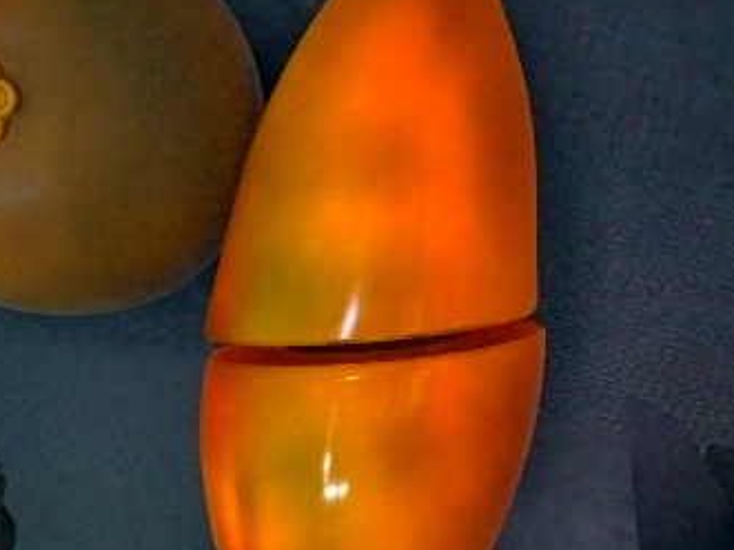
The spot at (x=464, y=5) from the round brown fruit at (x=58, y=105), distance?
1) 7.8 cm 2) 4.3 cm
2) 4.3 cm
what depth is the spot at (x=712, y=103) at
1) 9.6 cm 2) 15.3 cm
2) 15.3 cm
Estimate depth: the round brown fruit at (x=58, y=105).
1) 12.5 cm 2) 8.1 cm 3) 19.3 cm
1) 12.5 cm
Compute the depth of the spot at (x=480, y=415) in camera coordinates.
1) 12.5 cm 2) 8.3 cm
1) 12.5 cm
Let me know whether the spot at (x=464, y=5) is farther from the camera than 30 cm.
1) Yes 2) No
2) No
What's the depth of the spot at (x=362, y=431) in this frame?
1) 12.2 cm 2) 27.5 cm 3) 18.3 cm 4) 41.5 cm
1) 12.2 cm
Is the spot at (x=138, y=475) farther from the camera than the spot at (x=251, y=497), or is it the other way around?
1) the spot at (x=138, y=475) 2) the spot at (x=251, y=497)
1) the spot at (x=138, y=475)
